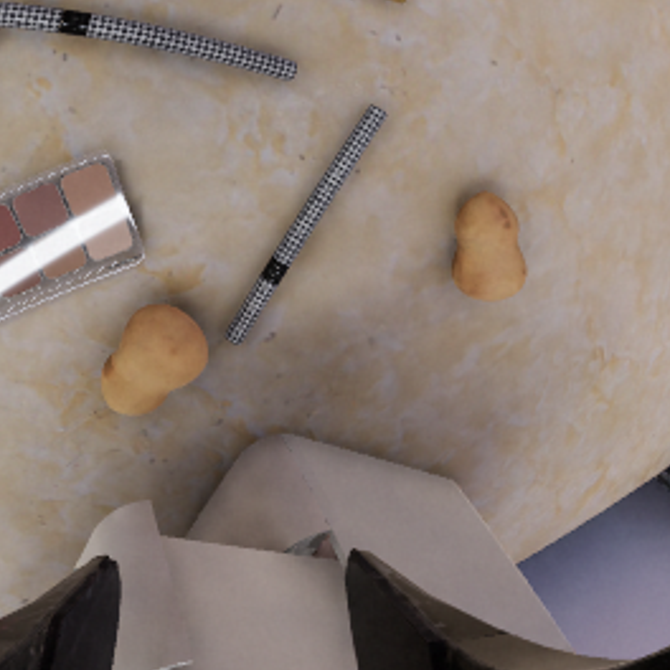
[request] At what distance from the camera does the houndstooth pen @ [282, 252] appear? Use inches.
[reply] 10.7 inches.
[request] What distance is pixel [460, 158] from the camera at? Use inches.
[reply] 11.6 inches.
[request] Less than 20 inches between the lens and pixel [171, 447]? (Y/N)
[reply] Y.
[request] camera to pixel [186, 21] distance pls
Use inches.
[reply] 8.4 inches.
